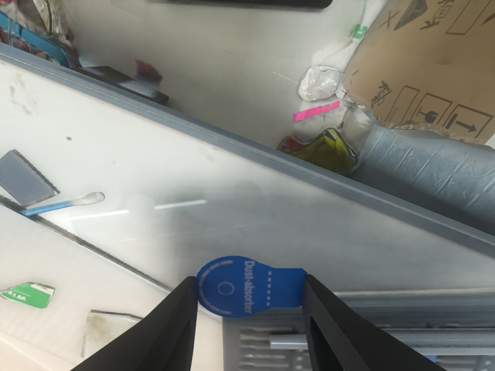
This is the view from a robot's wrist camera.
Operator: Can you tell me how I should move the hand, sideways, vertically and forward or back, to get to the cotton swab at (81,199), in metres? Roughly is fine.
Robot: 0.08 m left; 0.02 m up; 0.03 m forward
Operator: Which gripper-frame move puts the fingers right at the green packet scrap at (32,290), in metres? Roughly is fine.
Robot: 0.11 m left; 0.03 m down; 0.03 m forward
